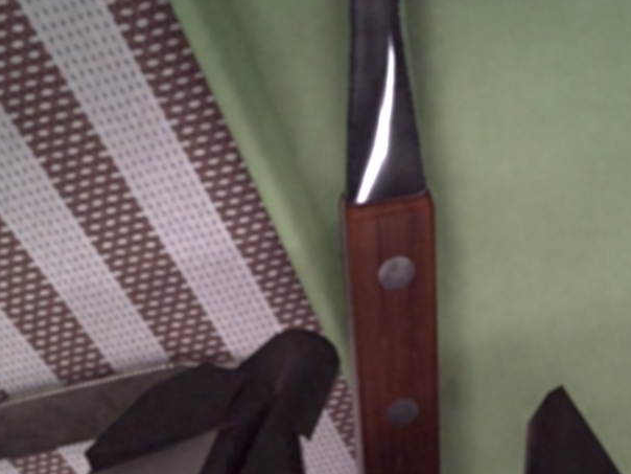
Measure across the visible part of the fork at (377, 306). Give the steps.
Actual span: about 1.4 cm
Opposite edges: (345, 307), (437, 305)
Span in the image = sqrt((437 - 345)^2 + (307 - 305)^2) = 92 px
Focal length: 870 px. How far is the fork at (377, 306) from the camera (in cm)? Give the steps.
Depth = focal length * actual span / span in the image = 870 * 1.4 / 92 = 13.2 cm
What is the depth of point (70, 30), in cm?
12.3
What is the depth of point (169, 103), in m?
0.130
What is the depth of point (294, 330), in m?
0.098
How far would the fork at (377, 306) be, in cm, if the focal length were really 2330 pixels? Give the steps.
Depth = focal length * actual span / span in the image = 2330 * 1.4 / 92 = 35.5 cm
